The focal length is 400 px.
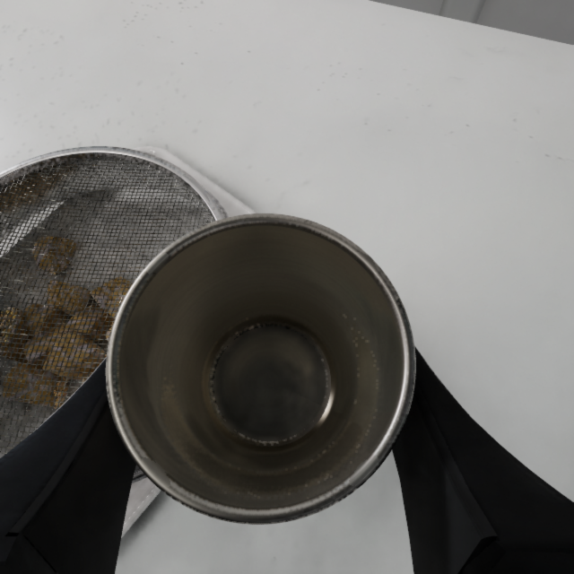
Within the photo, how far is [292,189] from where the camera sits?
0.993ft

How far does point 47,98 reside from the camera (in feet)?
1.150

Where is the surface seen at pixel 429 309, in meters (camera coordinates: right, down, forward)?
(0.094, 0.015, 0.263)

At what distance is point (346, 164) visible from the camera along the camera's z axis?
0.309m

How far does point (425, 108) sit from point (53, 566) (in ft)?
1.169

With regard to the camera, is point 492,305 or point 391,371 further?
point 492,305

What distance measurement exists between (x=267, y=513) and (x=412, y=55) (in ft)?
1.262

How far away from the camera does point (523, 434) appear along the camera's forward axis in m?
0.232

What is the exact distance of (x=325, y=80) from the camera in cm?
34.3

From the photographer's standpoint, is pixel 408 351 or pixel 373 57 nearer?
pixel 408 351

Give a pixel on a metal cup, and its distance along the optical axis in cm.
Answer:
(274,387), 15.1 cm

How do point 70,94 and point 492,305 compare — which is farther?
point 70,94

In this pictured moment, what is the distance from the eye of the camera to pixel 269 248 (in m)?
0.112

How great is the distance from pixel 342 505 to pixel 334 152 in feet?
0.809

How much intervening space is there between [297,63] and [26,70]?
249 millimetres

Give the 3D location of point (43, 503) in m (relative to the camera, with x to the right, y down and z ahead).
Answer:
(-0.045, 0.040, 0.074)

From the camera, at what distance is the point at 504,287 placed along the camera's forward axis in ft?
0.872

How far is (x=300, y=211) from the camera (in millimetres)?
295

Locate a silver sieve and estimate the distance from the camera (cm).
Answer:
[21, 178], 26.1 cm
